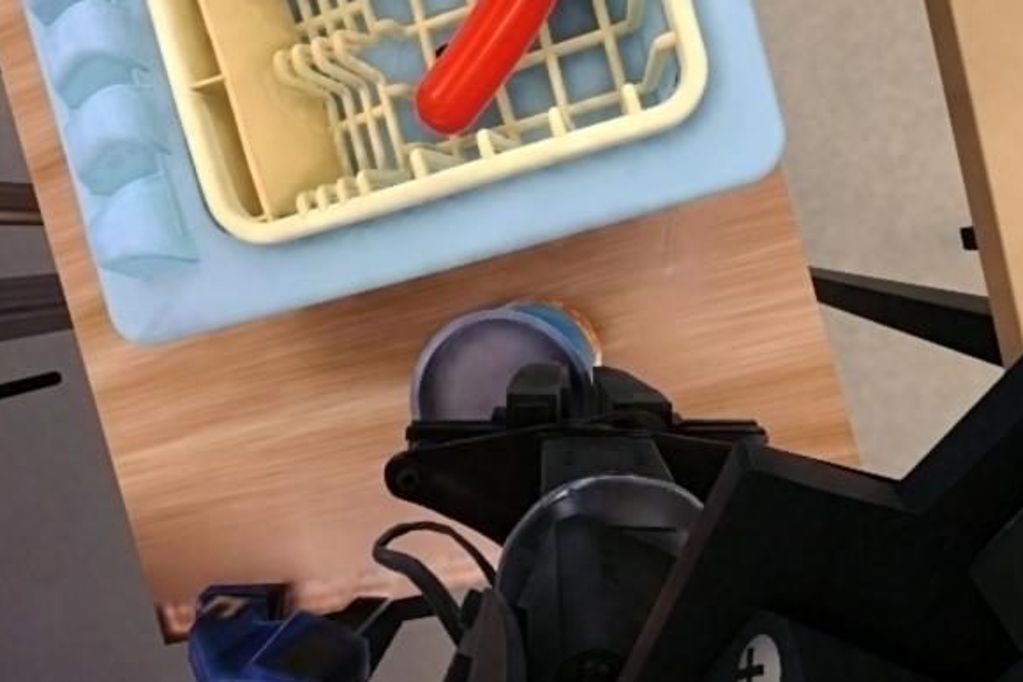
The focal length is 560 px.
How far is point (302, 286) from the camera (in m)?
0.21
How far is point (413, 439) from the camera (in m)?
0.16
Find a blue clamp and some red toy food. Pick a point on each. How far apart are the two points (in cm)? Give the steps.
Blue clamp: at (240, 628), depth: about 27.3 cm
Red toy food: at (478, 74), depth: about 21.9 cm
Difference across the image: about 27.8 cm
Depth difference = 27.3 - 21.9 = 5.4 cm
Distance = sqrt(difference across the image^2 + depth difference^2) = sqrt(27.8^2 + 5.4^2) = 28.3 cm
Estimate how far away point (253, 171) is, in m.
0.20
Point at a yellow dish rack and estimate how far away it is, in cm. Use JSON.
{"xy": [295, 147], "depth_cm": 22.3}
